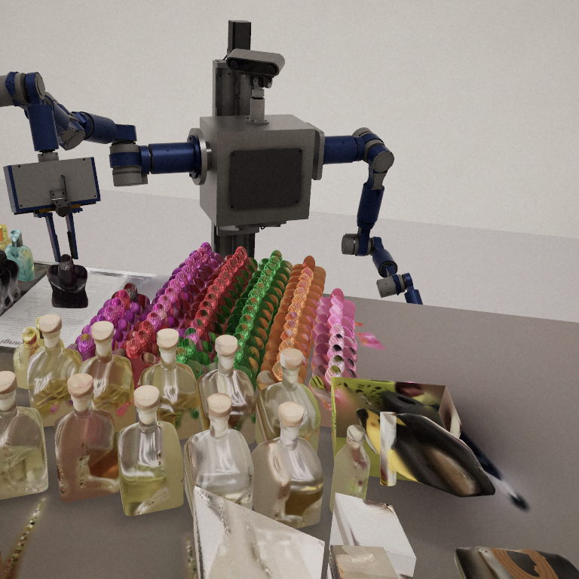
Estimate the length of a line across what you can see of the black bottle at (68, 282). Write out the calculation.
Physical size ≈ 6.9 cm
Endpoints: (49, 283), (86, 282)
Size in pixels = √((86 - 49)² + (283 - 282)²) = 37 px
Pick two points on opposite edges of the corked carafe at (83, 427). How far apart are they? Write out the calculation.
Physical size ≈ 17.6 cm
Endpoints: (80, 373), (89, 498)
Size in pixels = √((89 - 80)² + (498 - 373)²) = 125 px
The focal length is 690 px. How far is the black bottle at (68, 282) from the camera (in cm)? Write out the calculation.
Distance = focal length × physical size / size in pixels = 690 × 6.9 / 37 = 128.7 cm
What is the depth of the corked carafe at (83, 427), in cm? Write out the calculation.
Distance = focal length × physical size / size in pixels = 690 × 17.6 / 125 = 97.2 cm
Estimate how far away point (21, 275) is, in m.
1.504
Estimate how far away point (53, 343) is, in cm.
104.4
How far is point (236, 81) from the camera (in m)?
2.034
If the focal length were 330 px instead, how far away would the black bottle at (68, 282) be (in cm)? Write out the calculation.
Distance = focal length × physical size / size in pixels = 330 × 6.9 / 37 = 61.5 cm
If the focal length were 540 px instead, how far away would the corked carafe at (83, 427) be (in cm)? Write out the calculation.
Distance = focal length × physical size / size in pixels = 540 × 17.6 / 125 = 76.0 cm
